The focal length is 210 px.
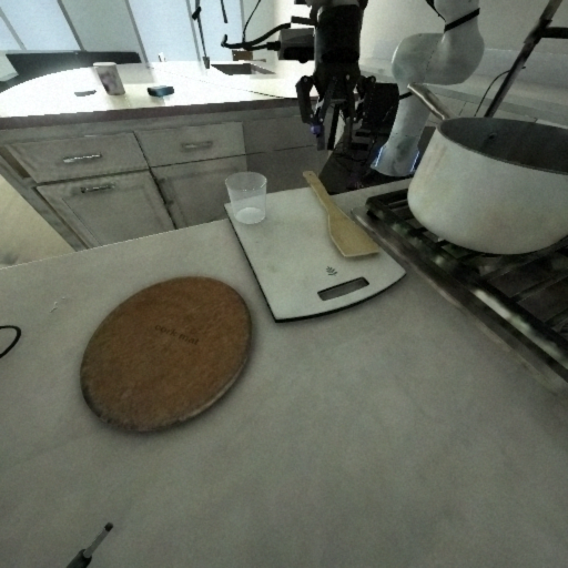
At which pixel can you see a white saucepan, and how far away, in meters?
[503, 212], 0.230 meters

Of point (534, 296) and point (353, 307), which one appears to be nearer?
point (353, 307)

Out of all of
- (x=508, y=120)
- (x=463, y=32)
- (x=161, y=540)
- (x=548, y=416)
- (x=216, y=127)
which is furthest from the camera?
(x=216, y=127)

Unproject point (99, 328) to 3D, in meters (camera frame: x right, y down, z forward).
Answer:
(-0.217, 0.053, 0.249)

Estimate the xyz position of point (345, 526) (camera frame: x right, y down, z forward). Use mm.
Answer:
(47, 184, 161)

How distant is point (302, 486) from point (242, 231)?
338mm

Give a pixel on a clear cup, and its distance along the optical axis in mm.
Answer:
(241, 195), 339 mm

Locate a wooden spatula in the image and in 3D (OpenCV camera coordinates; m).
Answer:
(355, 245), at (0.115, -0.062, 0.341)

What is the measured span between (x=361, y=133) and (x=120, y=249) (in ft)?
4.744

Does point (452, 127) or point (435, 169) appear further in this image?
point (452, 127)

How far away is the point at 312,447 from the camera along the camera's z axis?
7.50 inches

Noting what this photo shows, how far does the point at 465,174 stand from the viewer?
0.774ft

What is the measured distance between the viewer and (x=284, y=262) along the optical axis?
0.326 m

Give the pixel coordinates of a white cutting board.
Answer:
(271, 250)

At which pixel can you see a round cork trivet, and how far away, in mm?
(170, 383), 213 mm

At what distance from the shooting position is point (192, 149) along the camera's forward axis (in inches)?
44.77

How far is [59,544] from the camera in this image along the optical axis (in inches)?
6.00

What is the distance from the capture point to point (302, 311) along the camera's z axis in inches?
10.65

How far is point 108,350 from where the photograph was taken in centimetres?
23.3

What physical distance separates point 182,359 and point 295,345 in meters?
0.125

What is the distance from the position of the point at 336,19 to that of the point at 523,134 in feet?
1.048

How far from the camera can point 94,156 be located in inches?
38.62
